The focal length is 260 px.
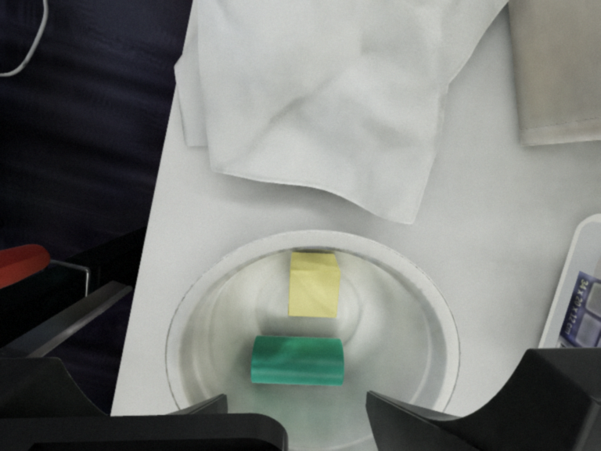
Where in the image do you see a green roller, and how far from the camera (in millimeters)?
(275, 358), 165 millimeters

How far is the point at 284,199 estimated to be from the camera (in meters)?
0.175

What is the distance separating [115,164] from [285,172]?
1.014 m

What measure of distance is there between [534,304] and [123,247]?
0.480 metres

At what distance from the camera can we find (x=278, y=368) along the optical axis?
0.537 feet

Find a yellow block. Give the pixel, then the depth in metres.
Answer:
(315,301), 0.150 metres

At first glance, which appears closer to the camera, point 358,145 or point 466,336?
point 358,145

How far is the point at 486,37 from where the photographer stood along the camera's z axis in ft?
0.498

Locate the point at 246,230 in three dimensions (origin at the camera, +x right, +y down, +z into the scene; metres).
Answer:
(-0.038, 0.004, 0.180)

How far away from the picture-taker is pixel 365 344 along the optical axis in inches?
7.55

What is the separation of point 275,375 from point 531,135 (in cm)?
21.6

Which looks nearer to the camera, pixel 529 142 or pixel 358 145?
pixel 358 145

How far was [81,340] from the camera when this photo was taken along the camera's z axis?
3.511 ft

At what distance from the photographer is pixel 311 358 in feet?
0.544

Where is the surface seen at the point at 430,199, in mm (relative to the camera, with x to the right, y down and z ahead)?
(88, -18, 174)

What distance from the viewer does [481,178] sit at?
17.0cm

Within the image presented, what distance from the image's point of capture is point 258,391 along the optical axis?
0.592 feet

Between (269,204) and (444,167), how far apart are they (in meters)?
0.119

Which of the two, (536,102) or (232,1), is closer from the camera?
(232,1)
